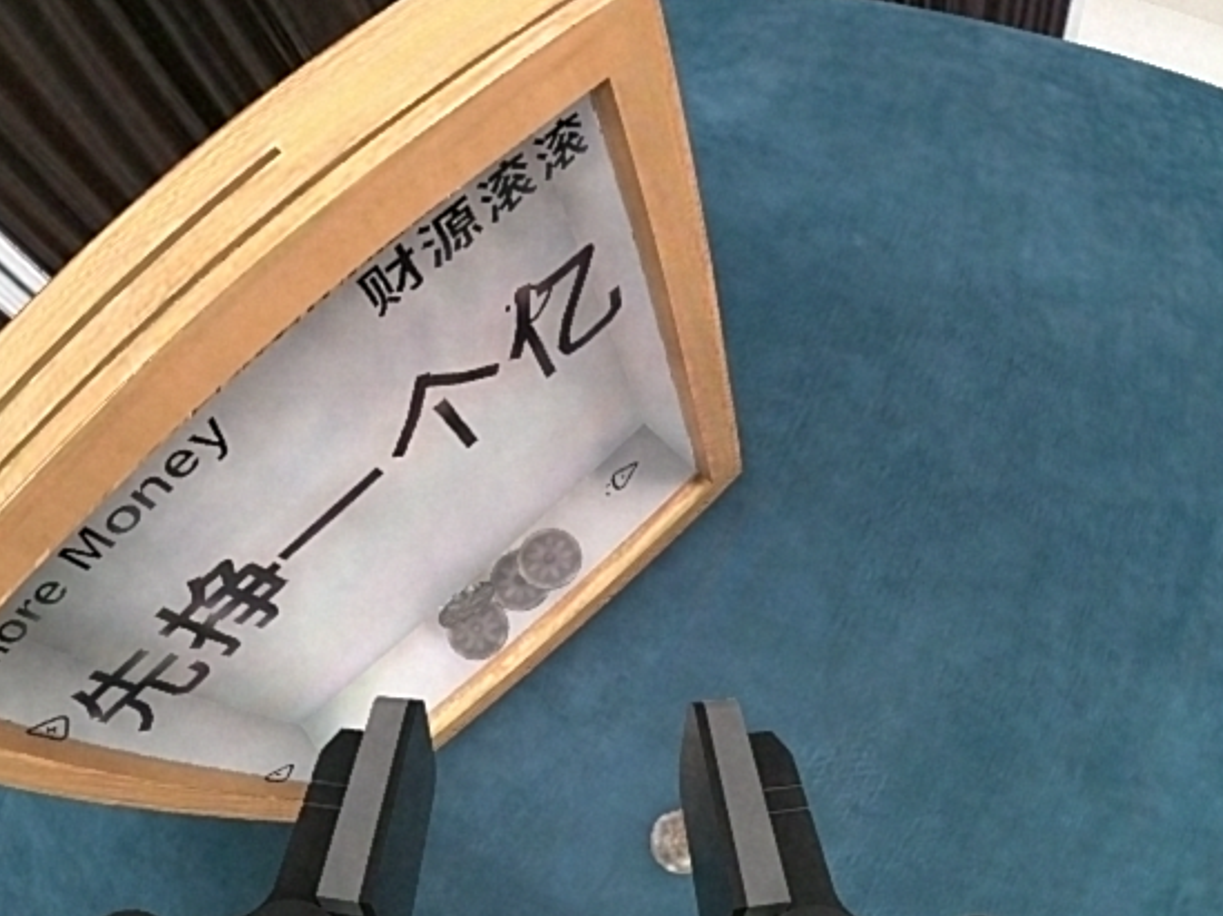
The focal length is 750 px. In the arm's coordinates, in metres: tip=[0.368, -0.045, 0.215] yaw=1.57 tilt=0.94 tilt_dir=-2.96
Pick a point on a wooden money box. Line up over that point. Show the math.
Wooden money box: pixel (379, 469)
Spot straight below the gripper: (680, 770)
Error right in the picture ≈ -0.046 m
Error up in the picture ≈ 0.063 m
Picture right, in the arm's axes = (cos(yaw), sin(yaw)) = (cos(1.57), sin(1.57)) = (0.001, 1.000)
Picture up, in the arm's axes = (-sin(yaw), cos(yaw)) = (-1.000, 0.001)
Move = error right × picture right + error up × picture up = -0.046 × (0.001, 1.000) + 0.063 × (-1.000, 0.001) = (-0.063, -0.046) m
New position = tip + move = (0.368, -0.045) + (-0.063, -0.046) = (0.305, -0.091) m
Distance to move = √((-0.063)² + (-0.046)²) = 0.078 m
Lined up before the move (within 0.02 m)? 0.078 ≥ 0.02, so no
